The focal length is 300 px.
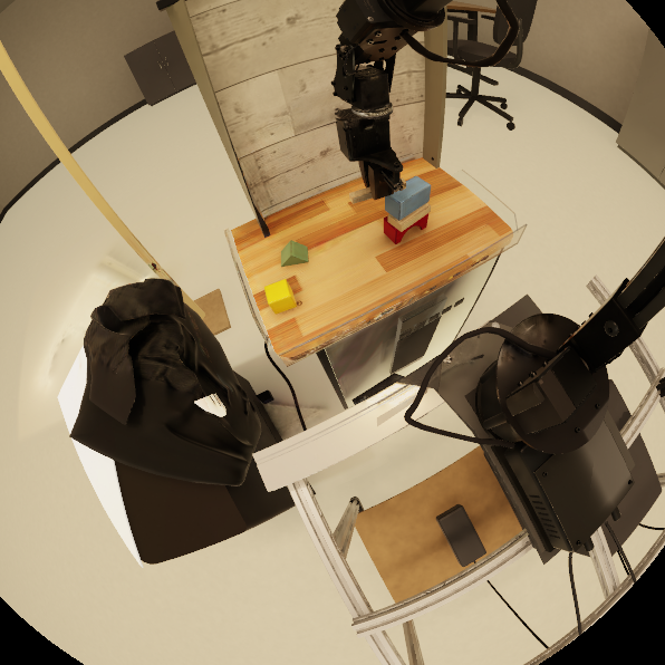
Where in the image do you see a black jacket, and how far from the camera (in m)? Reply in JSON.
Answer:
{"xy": [141, 415], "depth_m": 0.343}

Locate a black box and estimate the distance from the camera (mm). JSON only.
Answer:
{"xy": [150, 503], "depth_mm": 329}

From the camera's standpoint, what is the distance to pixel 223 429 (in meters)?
0.35

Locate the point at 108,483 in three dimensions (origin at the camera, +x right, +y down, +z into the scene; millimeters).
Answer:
(-345, 256, 339)

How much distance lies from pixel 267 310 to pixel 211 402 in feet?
0.46

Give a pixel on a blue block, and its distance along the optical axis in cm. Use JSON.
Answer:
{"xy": [397, 201], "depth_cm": 32.9}

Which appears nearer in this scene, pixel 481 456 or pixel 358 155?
pixel 358 155

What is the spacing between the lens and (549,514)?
167mm

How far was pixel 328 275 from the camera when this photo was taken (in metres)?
0.39

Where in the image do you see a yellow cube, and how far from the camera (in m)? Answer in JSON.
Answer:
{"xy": [285, 297], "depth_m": 0.347}

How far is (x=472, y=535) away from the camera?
18.99 inches

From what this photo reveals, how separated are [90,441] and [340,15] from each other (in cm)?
61.2

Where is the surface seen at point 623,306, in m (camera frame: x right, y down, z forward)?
(0.141, -0.006, 0.095)

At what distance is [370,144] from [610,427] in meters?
0.39

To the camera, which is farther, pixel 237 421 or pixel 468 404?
pixel 237 421

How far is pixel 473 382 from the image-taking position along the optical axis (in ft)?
0.86

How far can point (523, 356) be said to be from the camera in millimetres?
187

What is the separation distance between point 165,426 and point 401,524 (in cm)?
51.7

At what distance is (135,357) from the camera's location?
393 millimetres

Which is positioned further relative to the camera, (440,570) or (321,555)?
(440,570)

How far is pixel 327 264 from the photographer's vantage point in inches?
15.58
